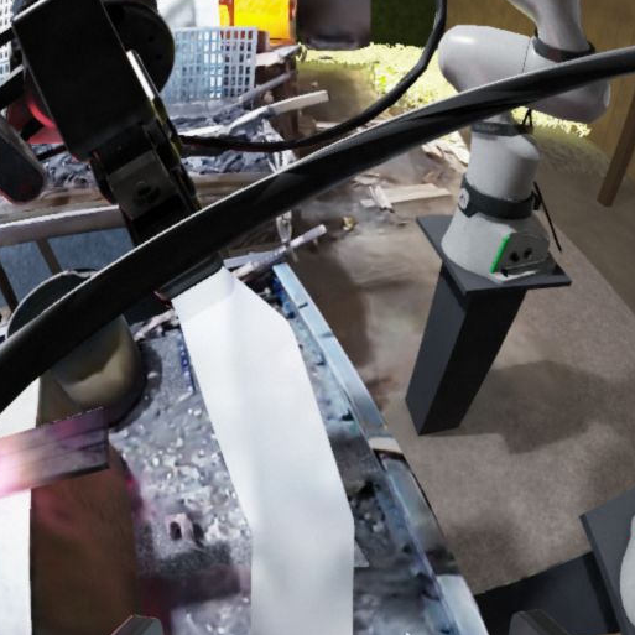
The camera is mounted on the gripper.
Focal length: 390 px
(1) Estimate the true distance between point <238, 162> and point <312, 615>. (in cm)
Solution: 84.3 cm
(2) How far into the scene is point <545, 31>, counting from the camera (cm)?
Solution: 34.7 cm
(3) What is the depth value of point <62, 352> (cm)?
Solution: 3.0 cm
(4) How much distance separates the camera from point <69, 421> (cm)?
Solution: 31.9 cm
